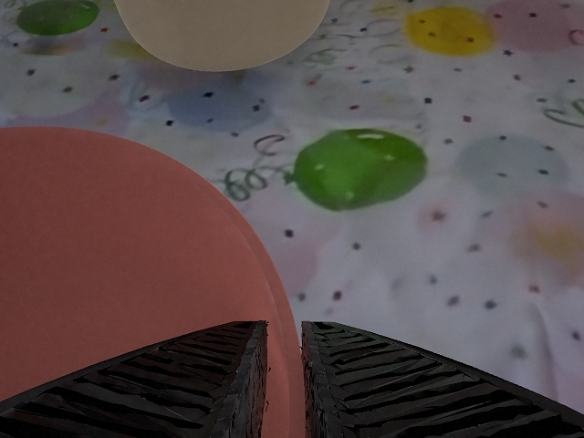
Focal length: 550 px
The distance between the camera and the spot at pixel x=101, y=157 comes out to 4.2 inches.
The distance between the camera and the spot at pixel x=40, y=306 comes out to 5.5 inches.
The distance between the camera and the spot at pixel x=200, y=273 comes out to 5.0 inches.
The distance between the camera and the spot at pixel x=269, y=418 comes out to 4.6 inches.
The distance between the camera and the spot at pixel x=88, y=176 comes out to 4.4 inches.
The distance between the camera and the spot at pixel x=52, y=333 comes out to 5.4 inches.
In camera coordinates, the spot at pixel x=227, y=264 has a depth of 4.3 inches.
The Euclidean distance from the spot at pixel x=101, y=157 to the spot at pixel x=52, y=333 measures 2.1 inches.
